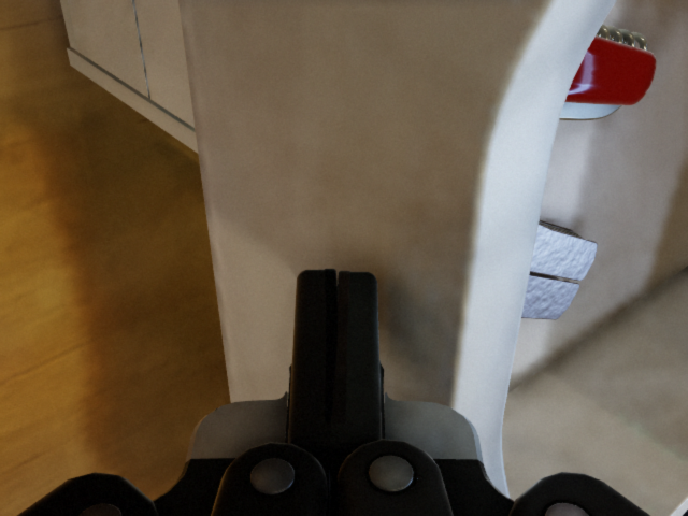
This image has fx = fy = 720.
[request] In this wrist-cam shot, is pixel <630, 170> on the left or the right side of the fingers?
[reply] right
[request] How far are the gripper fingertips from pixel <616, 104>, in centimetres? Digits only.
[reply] 13.8
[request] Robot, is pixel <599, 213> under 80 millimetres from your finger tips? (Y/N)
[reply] N
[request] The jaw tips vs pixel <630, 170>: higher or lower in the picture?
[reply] lower
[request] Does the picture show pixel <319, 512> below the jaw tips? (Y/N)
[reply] Y
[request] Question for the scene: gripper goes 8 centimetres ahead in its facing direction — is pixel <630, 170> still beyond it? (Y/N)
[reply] Y
